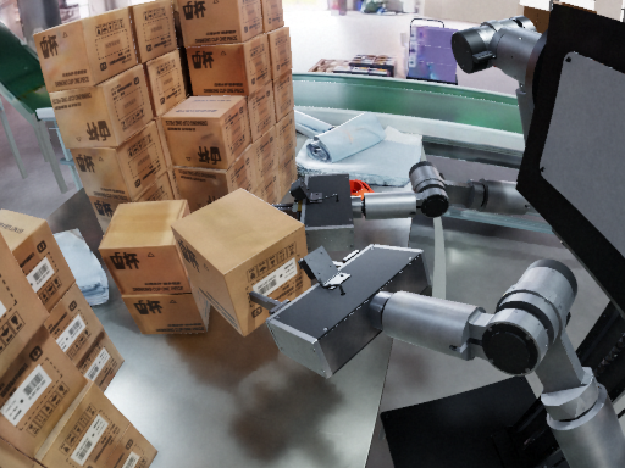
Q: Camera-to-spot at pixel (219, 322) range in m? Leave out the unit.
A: 0.756
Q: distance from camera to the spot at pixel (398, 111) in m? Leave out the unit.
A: 1.674
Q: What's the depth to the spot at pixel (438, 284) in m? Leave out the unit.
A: 1.615
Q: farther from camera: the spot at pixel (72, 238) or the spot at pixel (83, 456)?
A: spot at pixel (72, 238)
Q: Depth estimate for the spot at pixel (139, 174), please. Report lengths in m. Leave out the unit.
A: 0.697
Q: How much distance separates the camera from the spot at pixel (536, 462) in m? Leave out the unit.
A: 0.705
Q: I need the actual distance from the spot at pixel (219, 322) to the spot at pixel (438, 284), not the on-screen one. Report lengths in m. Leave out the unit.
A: 1.150
